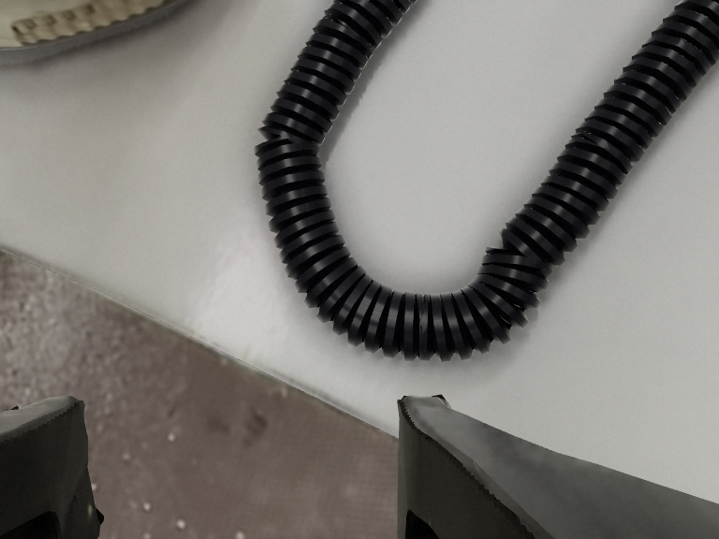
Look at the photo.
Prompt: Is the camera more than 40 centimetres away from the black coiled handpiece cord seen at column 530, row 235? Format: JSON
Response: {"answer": false}

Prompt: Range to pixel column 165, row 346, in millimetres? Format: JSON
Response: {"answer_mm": 201}

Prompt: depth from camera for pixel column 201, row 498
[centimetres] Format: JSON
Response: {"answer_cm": 19.7}

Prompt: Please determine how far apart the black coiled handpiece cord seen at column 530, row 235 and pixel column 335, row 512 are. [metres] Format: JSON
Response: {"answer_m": 0.077}

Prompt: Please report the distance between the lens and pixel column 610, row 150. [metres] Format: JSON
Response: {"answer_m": 0.187}

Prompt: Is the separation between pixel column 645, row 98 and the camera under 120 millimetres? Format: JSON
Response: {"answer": false}

